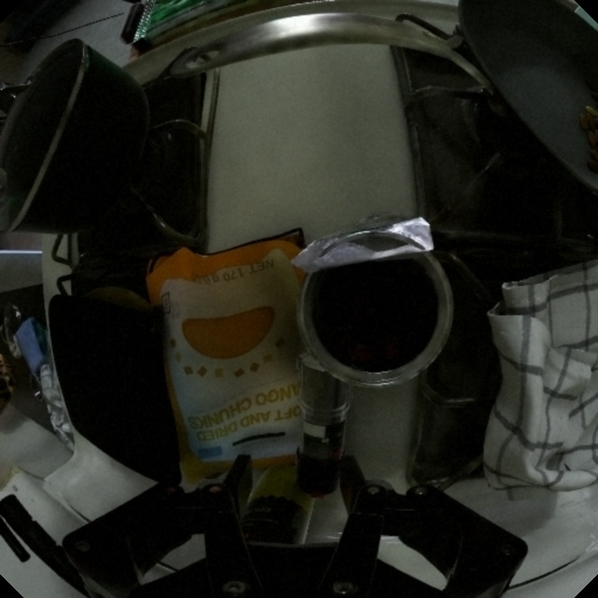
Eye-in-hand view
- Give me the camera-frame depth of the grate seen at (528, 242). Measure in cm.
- 16.7 cm
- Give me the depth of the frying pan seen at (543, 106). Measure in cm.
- 11.9 cm
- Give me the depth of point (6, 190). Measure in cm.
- 10.9 cm
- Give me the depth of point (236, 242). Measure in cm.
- 22.5 cm
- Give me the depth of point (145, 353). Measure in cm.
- 18.2 cm
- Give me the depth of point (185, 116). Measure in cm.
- 24.2 cm
